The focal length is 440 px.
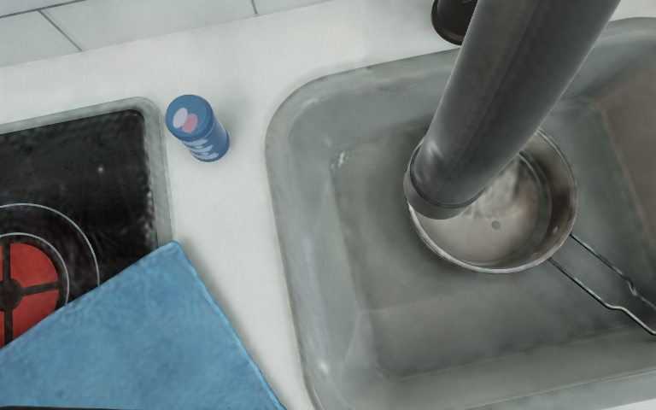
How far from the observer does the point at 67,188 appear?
0.225m

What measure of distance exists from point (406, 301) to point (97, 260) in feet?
0.564

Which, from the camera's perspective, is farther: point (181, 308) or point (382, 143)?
point (382, 143)

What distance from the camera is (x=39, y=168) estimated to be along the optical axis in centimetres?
22.9

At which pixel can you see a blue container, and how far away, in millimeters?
[208, 144], 211 millimeters

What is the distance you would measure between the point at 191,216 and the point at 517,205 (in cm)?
19.8

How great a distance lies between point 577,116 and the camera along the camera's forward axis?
0.295 meters

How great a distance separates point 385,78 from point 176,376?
175mm

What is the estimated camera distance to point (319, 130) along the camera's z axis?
0.842 feet

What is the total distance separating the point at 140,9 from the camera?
0.748ft

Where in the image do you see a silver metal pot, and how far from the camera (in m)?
(536, 216), 0.280 m

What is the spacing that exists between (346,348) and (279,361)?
0.131ft

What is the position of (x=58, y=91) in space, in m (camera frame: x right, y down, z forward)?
(-0.148, -0.062, 0.244)

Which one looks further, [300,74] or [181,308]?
[300,74]

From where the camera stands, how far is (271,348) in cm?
20.7

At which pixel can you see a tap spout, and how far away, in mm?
[527,69], 73 mm

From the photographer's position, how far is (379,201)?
0.287 meters

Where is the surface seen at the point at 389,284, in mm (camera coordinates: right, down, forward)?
(38, 49, 274)

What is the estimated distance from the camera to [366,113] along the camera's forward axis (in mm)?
258
